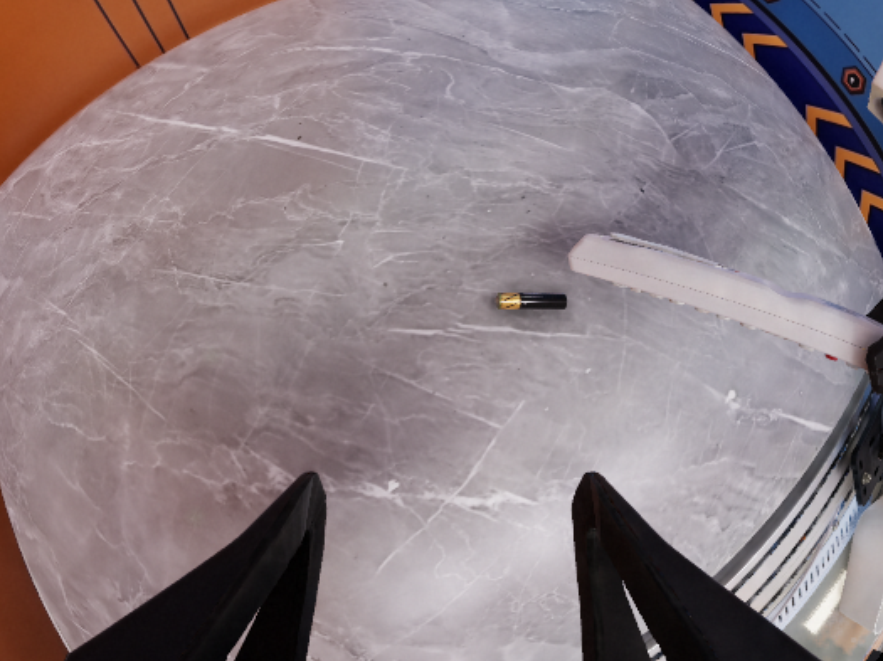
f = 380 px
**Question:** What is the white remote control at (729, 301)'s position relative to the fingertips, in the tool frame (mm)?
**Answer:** Travel 111 millimetres to the right, 34 millimetres up and 55 millimetres forward.

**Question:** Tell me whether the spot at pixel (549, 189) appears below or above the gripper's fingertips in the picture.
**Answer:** In the picture, the spot at pixel (549, 189) is above the gripper's fingertips.

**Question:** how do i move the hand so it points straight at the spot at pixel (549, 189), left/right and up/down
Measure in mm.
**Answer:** About 70 millimetres to the right and 46 millimetres up.

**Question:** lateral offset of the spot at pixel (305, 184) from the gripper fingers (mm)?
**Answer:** 103 millimetres to the left to line up with the spot at pixel (305, 184).

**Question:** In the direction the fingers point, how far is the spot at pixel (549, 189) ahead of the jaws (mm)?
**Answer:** The spot at pixel (549, 189): 212 millimetres.

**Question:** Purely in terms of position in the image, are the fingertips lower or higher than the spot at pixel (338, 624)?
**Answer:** The fingertips are higher in the image.

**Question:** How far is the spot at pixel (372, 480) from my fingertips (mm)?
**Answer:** 127 millimetres from the fingertips.

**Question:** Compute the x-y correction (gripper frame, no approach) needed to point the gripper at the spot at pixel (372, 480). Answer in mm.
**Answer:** In the tool frame, pointing the fingers straight at the spot at pixel (372, 480) calls for a shift of 43 millimetres to the left and 93 millimetres down.

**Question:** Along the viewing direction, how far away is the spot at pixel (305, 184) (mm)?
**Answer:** Around 249 millimetres.

